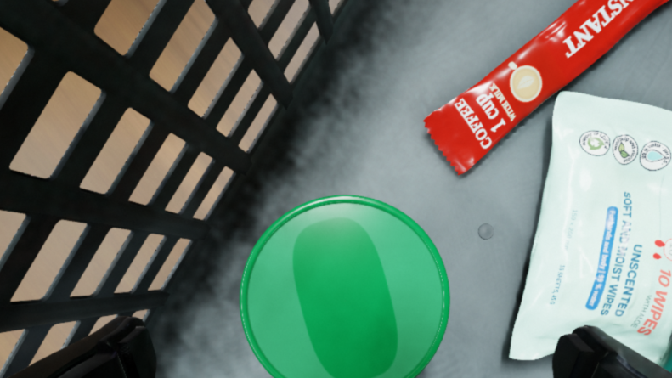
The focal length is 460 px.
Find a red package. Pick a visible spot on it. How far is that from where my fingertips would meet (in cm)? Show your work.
Where the fingertips would meet: at (356, 344), depth ~ 10.7 cm
Red package: at (573, 41), depth ~ 21.5 cm
Forward = object depth - fingertip depth = 21.5 - 10.7 = 10.8 cm
Right of the fingertips ~ 9.8 cm
Down from the fingertips ~ -12.3 cm
Distance = sqrt(forward**2 + right**2 + down**2) = sqrt(10.8**2 + 9.8**2 + (-12.3)**2) = 19.1 cm
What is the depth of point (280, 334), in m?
0.143
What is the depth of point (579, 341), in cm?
10.0
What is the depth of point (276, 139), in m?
0.219
